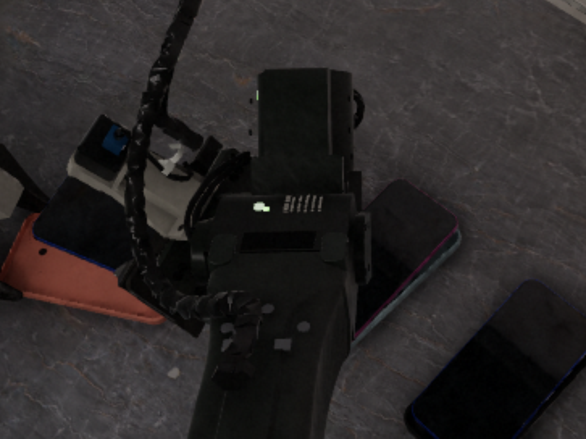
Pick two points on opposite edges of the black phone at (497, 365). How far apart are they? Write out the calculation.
Real size ≈ 7.1 cm
Endpoints: (469, 340), (542, 406)
Apparent size = √((542 - 469)² + (406 - 340)²) = 98 px
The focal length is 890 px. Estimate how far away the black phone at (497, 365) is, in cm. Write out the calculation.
Depth = focal length × real size / apparent size = 890 × 7.1 / 98 = 64.5 cm
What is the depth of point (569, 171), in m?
0.785
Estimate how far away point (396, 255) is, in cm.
72.9
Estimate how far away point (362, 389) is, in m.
0.690
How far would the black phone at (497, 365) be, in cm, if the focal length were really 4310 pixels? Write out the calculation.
Depth = focal length × real size / apparent size = 4310 × 7.1 / 98 = 312.3 cm
